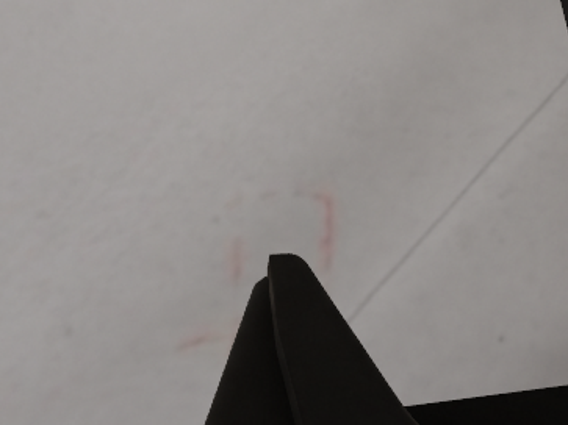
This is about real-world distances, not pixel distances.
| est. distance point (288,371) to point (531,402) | 55 mm |
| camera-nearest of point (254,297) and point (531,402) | point (254,297) |
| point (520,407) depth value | 139 mm |
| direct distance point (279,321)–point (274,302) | 4 mm |
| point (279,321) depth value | 99 mm |
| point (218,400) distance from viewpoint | 92 mm |
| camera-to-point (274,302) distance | 104 mm |
